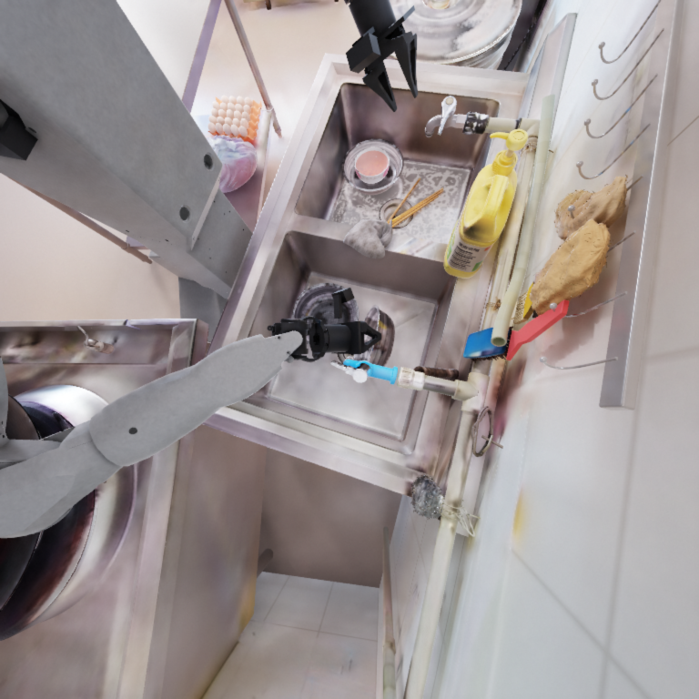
[request] is the spot at pixel (149, 334) further away than 100 cm from cam
Answer yes or no.
[reply] No.
[request] From the camera's point of view, is the grey cloth @ (366, 232) or the egg trays @ (226, 118) farther away?
[reply] egg trays
[request] What's the distance from my viewpoint to the spot at pixel (55, 654)? [cm] Number only.
[reply] 62.9
[request] How far away from the viewer does the spot at pixel (157, 138) sit? [cm] Number only.
[reply] 46.0
